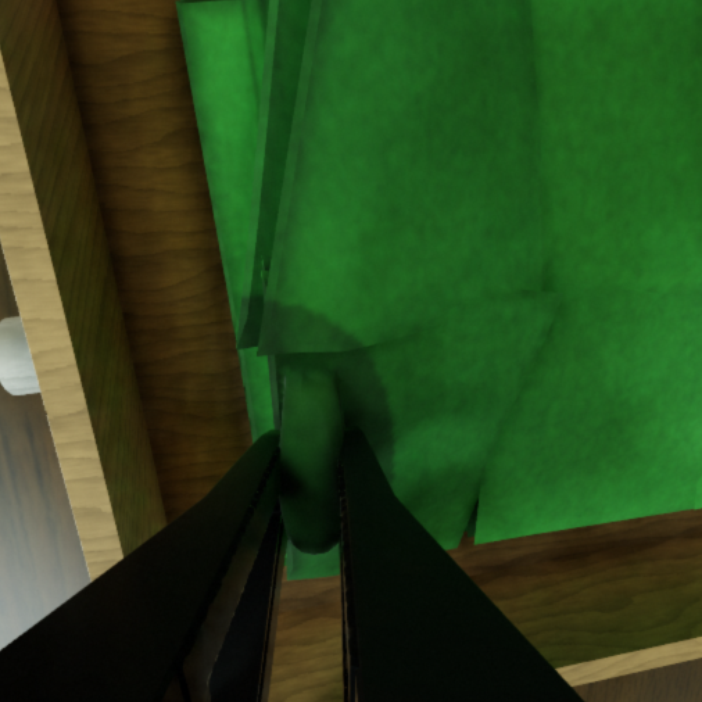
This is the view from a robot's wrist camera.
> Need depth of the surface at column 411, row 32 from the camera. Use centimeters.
10.4
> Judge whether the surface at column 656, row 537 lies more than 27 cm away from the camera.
Nope
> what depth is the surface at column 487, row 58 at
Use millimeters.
113
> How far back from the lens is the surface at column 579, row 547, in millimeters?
197
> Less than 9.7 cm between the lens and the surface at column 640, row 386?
Nope
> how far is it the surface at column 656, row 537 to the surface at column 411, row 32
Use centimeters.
18.6
